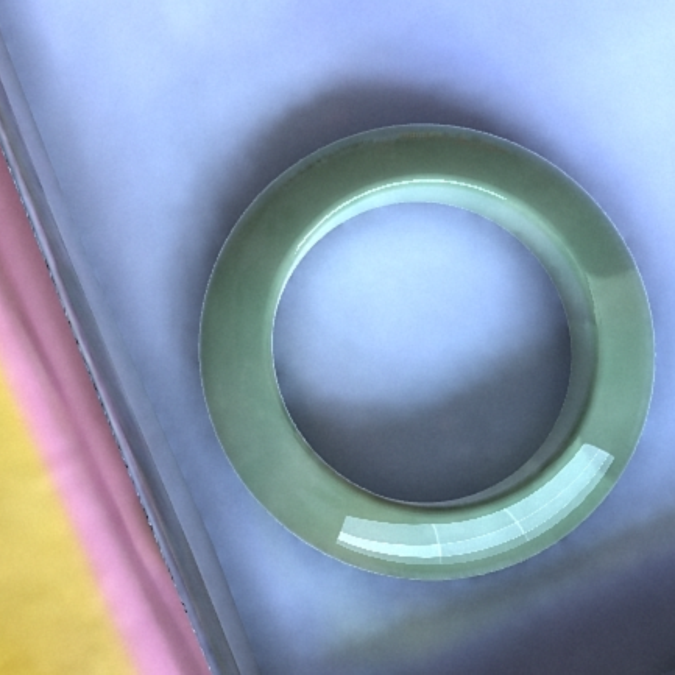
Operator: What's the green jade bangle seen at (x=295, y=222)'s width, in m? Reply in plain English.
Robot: To fit around the green jade bangle seen at (x=295, y=222), the fingers should spread 0.082 m.
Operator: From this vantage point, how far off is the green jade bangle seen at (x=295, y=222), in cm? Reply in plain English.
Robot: The green jade bangle seen at (x=295, y=222) lies at roughly 25.9 cm from the camera.
